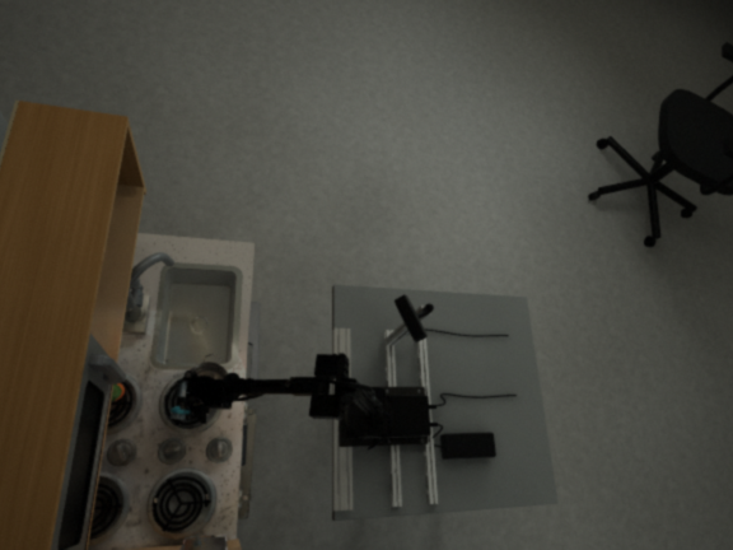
**Question:** Please tell me the depth of the power supply located at x=481, y=450 as seen from the camera. Use centimetres. No need to be exact. Spell it out.
**Answer:** one hundred nineteen centimetres

**Question:** Tell me the distance from the viewpoint to the microwave door located at x=71, y=518. Use centimetres. No need to be exact. Spell it out.
**Answer:** seventy-six centimetres

**Question:** From the camera, how far is the point at x=40, y=107, in centimetres? No need to be exact. Spell it out.
**Answer:** eighty-five centimetres

**Question:** How much farther than the tap spout located at x=153, y=260 is the point at x=552, y=265 from the camera, in centimetres? No need to be exact. Spell it out.
**Answer:** one hundred twenty-six centimetres

**Question:** From this vantage point, how far off is the point at x=398, y=285, in centimetres? No need to be exact. Spell it out.
**Answer:** two hundred eight centimetres

**Question:** The point at x=70, y=256 is how far from the camera, in centimetres? No need to be exact. Spell it out.
**Answer:** seventy-eight centimetres

**Question:** Give the depth of the point at x=516, y=167 relative to the camera. Use centimetres. No need to be exact. Spell it out.
**Answer:** two hundred forty-eight centimetres

**Question:** Estimate how far from the lens the point at x=601, y=427 is. Use centimetres. No need to be exact. Spell it out.
**Answer:** two hundred seven centimetres

